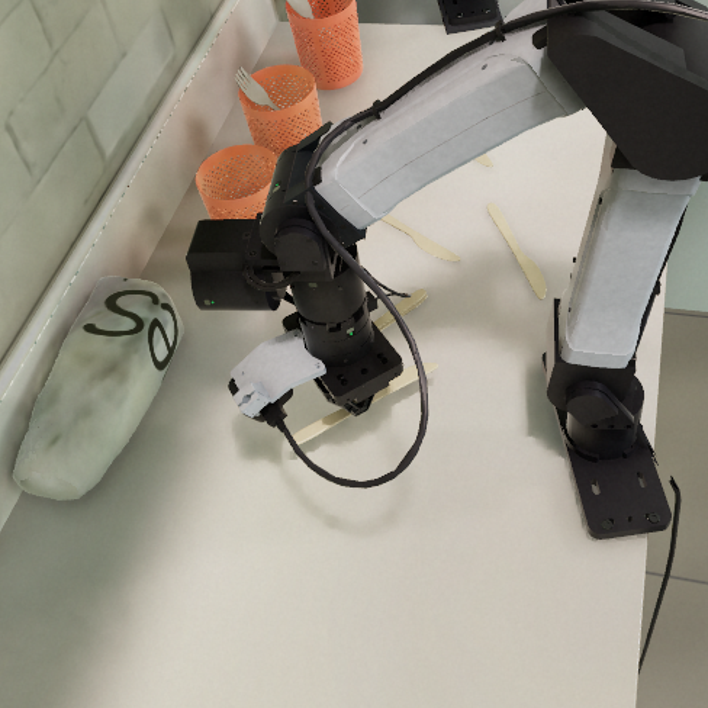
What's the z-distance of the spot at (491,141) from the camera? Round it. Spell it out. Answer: Fifty-five centimetres.
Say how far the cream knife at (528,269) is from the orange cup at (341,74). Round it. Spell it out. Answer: Forty-two centimetres.
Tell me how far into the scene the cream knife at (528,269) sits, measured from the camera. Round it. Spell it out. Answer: Ninety-seven centimetres.
